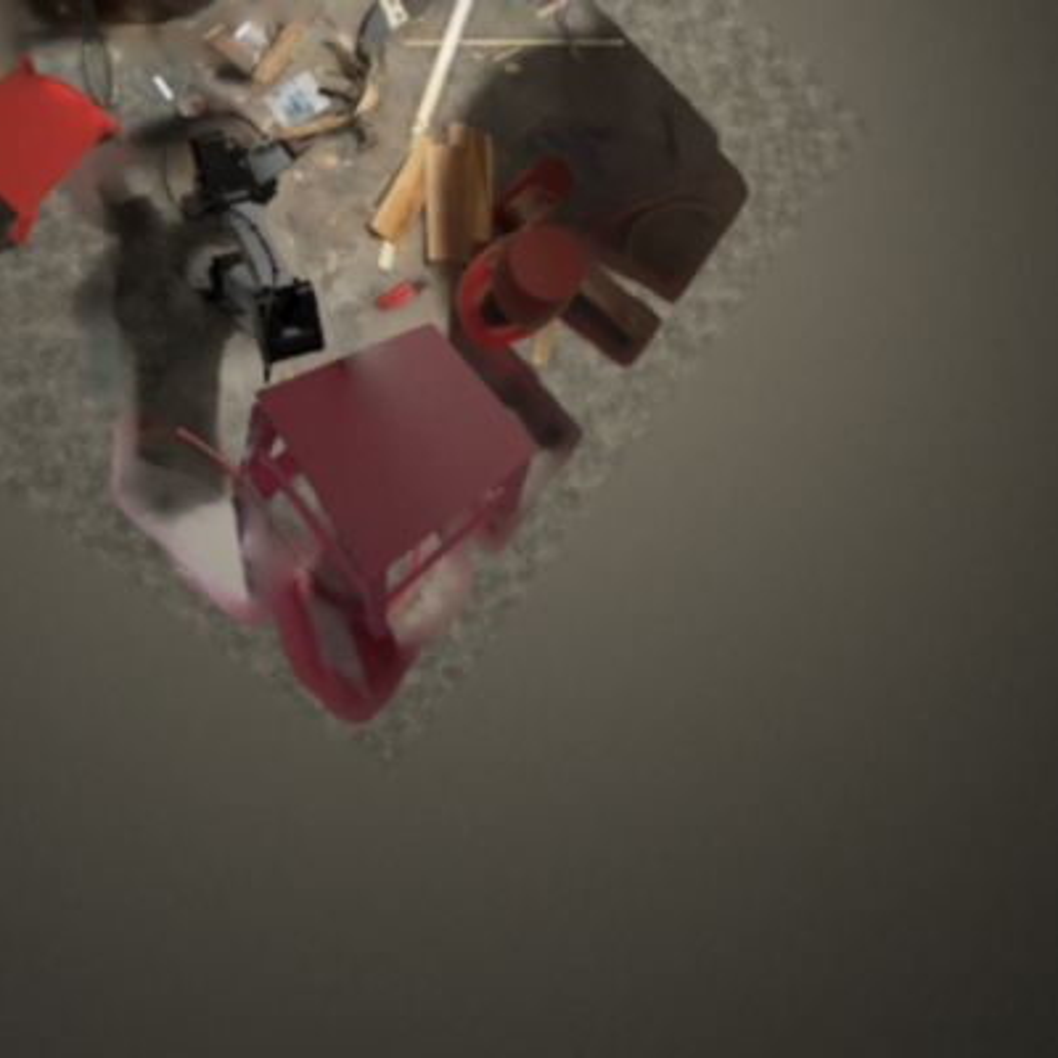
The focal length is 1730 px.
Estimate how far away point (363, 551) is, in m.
2.729
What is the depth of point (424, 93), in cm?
314.1
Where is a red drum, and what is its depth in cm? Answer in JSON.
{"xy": [514, 284], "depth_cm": 288.8}
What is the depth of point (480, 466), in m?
2.817
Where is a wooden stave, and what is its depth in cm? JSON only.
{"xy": [482, 220], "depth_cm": 316.5}
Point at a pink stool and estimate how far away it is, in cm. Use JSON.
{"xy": [339, 419], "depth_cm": 273.2}
